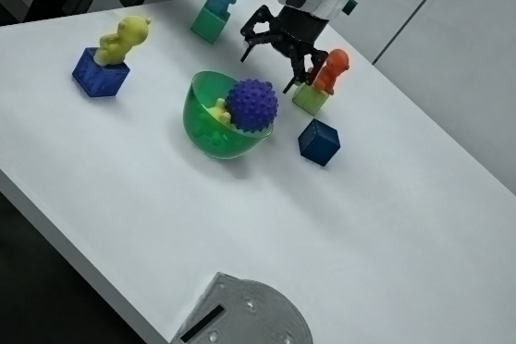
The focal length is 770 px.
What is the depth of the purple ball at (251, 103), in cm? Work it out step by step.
True size ≈ 8.3 cm
Edges: (248, 132), (254, 79)
Apparent size = √((254 − 248)² + (132 − 79)²) = 53 px
Depth = focal length × true size ÷ apparent size = 770 × 8.3 ÷ 53 = 120.6 cm
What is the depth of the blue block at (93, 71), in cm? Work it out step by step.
True size ≈ 7.3 cm
Edges: (77, 63), (120, 86)
Apparent size = √((120 − 77)² + (86 − 63)²) = 49 px
Depth = focal length × true size ÷ apparent size = 770 × 7.3 ÷ 49 = 114.7 cm
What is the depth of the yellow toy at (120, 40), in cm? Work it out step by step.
True size ≈ 9.4 cm
Edges: (97, 63), (143, 19)
Apparent size = √((143 − 97)² + (63 − 19)²) = 64 px
Depth = focal length × true size ÷ apparent size = 770 × 9.4 ÷ 64 = 113.1 cm
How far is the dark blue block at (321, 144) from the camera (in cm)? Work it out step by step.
True size ≈ 7.7 cm
Edges: (301, 133), (336, 152)
Apparent size = √((336 − 301)² + (152 − 133)²) = 40 px
Depth = focal length × true size ÷ apparent size = 770 × 7.7 ÷ 40 = 148.2 cm
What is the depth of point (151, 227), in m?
1.035
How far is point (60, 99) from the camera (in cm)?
111.8
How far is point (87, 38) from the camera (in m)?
1.272
